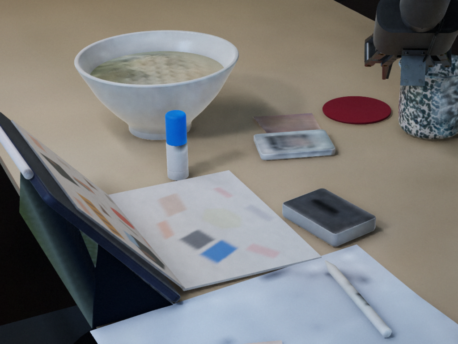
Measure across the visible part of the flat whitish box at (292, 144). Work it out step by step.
True size ≈ 9.4 cm
Edge pixels: (256, 147), (331, 141)
Size in the image = sqrt((331 - 256)^2 + (147 - 141)^2) = 75 px
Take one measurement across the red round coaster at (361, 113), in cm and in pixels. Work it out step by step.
True size ≈ 9.2 cm
Edge pixels: (322, 110), (391, 110)
Size in the image = 391 - 322 = 69 px
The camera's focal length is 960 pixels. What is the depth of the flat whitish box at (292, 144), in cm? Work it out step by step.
Distance = focal length * true size / size in the image = 960 * 9.4 / 75 = 120.3 cm
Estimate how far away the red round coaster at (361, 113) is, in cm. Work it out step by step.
Distance = focal length * true size / size in the image = 960 * 9.2 / 69 = 128.0 cm
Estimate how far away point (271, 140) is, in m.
1.199
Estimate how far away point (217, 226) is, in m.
1.017
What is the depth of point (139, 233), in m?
1.005
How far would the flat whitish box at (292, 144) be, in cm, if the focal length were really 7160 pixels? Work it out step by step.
Distance = focal length * true size / size in the image = 7160 * 9.4 / 75 = 897.4 cm
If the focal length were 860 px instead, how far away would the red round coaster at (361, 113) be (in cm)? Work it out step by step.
Distance = focal length * true size / size in the image = 860 * 9.2 / 69 = 114.7 cm
